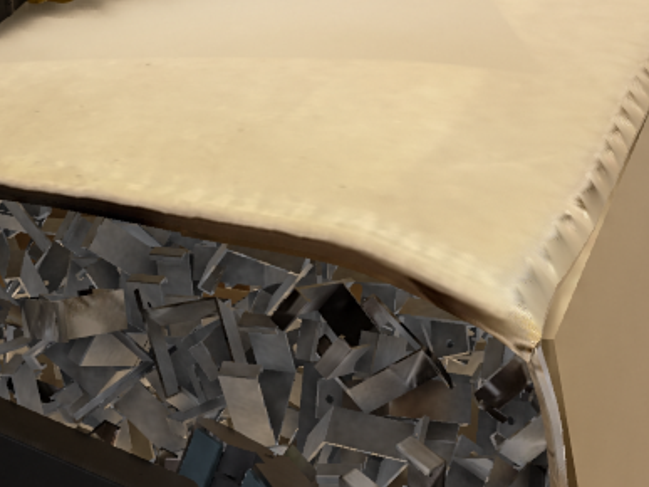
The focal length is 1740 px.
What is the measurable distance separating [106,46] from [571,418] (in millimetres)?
220

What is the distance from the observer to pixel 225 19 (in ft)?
2.129

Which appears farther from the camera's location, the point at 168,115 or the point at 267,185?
the point at 168,115

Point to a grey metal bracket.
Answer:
[368, 400]

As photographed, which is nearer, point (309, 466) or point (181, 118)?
point (181, 118)

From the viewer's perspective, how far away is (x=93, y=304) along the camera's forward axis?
83.9 centimetres

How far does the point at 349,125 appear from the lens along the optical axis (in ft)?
1.831

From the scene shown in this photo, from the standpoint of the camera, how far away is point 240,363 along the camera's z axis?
804 millimetres

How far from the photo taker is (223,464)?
0.627 metres

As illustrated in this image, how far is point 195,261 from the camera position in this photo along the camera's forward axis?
937 millimetres

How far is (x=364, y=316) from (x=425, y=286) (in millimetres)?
349

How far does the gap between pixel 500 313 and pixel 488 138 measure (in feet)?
0.360

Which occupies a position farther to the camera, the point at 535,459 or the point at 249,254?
the point at 249,254

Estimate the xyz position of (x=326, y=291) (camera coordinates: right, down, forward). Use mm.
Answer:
(1, 23, 831)

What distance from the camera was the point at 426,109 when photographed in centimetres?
58.2

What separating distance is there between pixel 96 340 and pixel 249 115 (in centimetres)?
33.0

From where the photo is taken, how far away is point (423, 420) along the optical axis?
0.794 meters

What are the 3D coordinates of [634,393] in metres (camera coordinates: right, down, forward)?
(0.104, 0.050, 0.588)
